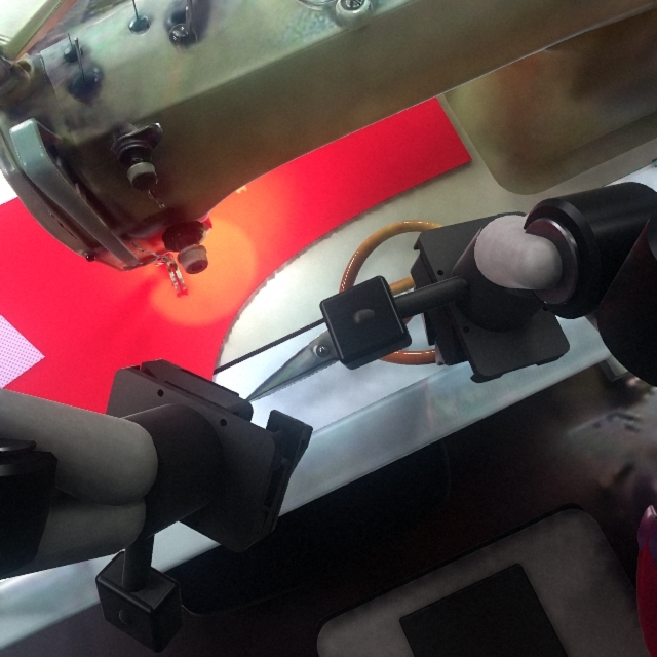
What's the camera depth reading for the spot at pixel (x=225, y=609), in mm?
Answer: Somewhere near 1136 millimetres.
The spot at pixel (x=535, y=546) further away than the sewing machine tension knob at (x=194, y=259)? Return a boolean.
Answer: true
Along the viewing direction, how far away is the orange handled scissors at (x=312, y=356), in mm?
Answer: I'd say 529 millimetres.
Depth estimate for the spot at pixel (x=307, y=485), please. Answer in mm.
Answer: 553 millimetres.
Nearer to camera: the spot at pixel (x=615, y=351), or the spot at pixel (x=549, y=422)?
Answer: The spot at pixel (x=615, y=351) is the nearer one.
